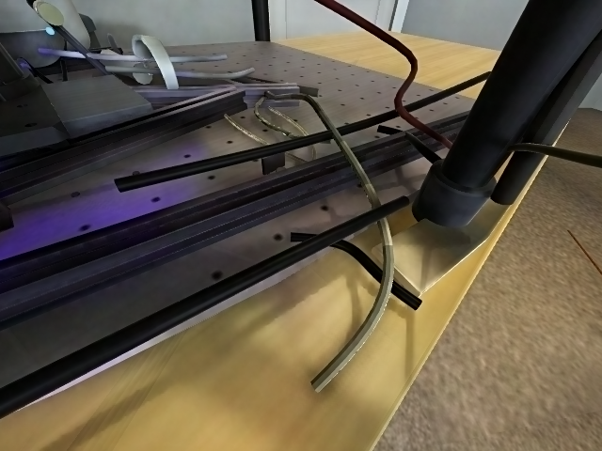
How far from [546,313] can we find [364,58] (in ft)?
3.792

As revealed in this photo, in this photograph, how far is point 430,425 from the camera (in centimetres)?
64.4

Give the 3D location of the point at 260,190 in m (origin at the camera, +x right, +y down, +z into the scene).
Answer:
(-0.025, -0.022, 0.145)

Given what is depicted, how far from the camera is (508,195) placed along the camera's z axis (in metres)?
0.122

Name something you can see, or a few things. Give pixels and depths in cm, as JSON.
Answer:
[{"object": "dark red wire", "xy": [400, 48], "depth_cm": 15.3}]

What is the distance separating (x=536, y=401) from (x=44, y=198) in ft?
3.870

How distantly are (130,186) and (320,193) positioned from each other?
105 millimetres

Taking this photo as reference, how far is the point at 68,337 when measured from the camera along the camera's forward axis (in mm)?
99

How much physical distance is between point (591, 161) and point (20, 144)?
0.276m

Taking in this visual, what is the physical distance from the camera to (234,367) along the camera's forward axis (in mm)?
104

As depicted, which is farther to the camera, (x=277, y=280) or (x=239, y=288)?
(x=277, y=280)

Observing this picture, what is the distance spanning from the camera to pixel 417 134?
0.665ft

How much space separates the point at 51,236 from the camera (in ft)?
0.444

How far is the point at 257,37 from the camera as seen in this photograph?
22.21 inches

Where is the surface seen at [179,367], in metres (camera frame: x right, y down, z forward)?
(-0.053, 0.063, 0.103)

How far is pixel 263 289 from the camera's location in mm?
128

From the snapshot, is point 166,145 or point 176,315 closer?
point 176,315

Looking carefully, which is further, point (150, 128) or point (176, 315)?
point (150, 128)
